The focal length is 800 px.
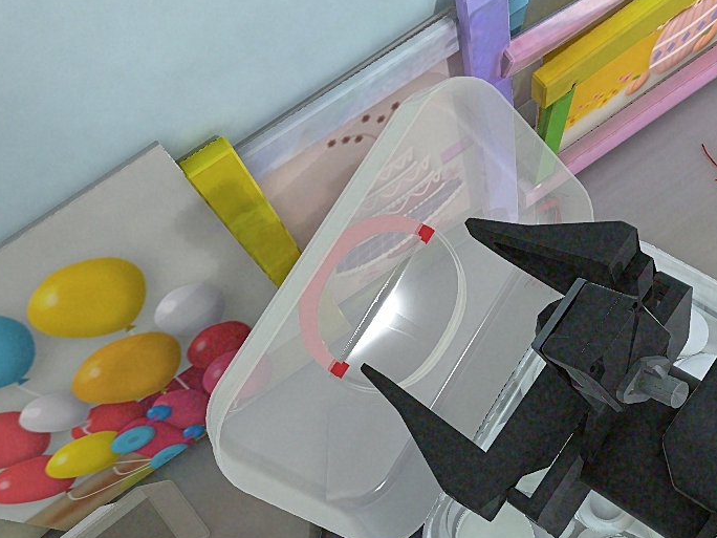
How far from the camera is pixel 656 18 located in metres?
0.401

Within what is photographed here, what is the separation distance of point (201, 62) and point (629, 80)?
12.12 inches

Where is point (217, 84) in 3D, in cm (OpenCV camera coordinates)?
(-5.1, -6.7, 30.3)

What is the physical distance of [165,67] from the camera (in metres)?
0.274

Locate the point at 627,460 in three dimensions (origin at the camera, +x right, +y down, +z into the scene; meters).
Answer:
(0.094, 0.067, 0.269)

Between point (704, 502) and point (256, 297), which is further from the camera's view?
point (256, 297)

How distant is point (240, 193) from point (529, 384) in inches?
8.44

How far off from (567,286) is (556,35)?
0.126 m

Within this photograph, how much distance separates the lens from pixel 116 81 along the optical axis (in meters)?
0.265

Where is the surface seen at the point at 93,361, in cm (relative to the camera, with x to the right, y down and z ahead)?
(-12.6, 4.5, 39.1)

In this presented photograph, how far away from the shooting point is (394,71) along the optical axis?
35.9 cm

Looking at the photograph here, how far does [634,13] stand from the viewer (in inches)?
15.48

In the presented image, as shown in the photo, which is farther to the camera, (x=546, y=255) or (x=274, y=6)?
(x=546, y=255)

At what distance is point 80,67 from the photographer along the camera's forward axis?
0.815ft

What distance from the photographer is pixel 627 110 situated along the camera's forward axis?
0.518m

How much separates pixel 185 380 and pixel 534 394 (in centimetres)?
23.4

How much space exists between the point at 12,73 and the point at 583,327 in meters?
0.173

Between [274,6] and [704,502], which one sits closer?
[704,502]

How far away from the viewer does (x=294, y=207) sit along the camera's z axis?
0.406 metres

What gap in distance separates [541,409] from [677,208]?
11.94 inches

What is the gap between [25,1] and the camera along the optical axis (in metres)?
0.213

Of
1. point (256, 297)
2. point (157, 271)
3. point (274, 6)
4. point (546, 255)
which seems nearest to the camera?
point (274, 6)

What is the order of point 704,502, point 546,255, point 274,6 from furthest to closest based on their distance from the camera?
point 546,255 > point 274,6 > point 704,502
